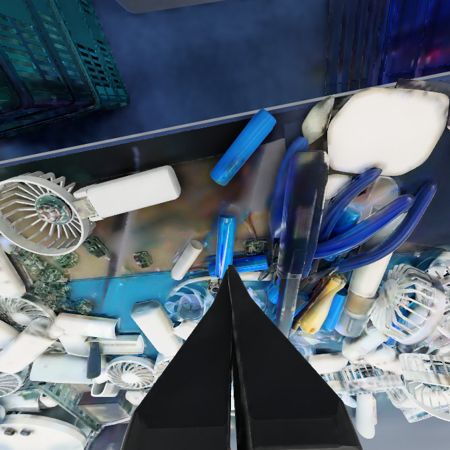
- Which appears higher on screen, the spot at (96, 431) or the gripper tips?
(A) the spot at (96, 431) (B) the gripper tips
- (B)
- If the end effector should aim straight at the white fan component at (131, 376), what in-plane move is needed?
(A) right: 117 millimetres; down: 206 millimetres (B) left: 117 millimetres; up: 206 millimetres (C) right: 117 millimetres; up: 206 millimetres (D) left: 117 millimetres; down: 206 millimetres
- (D)
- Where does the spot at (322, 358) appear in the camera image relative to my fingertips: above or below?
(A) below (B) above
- (A)
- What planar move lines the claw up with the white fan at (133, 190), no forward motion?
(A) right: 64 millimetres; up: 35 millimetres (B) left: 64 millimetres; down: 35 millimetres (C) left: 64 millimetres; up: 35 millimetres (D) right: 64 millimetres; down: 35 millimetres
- (C)
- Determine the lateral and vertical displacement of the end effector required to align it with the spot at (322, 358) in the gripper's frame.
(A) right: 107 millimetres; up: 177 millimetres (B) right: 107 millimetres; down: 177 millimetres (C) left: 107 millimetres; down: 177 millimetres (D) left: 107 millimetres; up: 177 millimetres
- (B)
